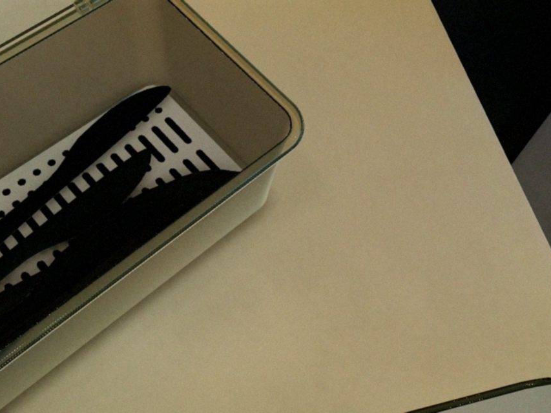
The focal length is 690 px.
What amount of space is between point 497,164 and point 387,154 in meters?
0.06

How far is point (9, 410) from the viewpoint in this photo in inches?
10.96

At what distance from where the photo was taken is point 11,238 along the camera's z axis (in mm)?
301

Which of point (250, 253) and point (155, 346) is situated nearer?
point (155, 346)

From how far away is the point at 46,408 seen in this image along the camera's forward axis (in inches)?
11.02

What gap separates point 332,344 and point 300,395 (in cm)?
2.7

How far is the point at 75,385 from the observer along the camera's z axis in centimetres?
28.5

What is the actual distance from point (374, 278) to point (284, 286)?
0.138 ft

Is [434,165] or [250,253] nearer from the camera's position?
[250,253]

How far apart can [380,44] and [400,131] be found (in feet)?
0.19

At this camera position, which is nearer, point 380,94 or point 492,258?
point 492,258

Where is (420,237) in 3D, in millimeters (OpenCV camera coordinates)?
(69, 15, 328)

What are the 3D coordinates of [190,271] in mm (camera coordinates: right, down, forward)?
(-39, 30, 311)

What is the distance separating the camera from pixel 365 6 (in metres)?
0.39

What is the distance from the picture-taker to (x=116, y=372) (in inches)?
11.37

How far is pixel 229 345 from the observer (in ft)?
0.98

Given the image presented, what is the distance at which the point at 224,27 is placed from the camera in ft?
1.24
